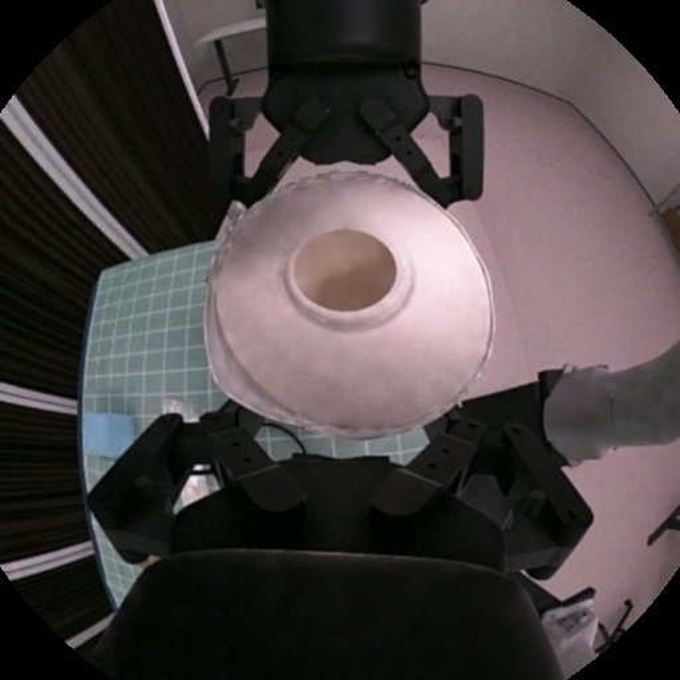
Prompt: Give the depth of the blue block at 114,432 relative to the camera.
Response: 34.2 cm from the camera.

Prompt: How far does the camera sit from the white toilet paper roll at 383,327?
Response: It's 9.8 cm away.

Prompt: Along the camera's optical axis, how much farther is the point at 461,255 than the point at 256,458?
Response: by 4.1 cm

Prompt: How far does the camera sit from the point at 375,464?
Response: The camera is 7.9 cm from the point at 375,464.

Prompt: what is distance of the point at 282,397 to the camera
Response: It's about 9.0 cm away.

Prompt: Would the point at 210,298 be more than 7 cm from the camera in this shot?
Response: Yep

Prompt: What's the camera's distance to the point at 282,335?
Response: Estimated at 9.8 cm.

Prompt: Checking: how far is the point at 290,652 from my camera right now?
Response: That's 1.2 cm.

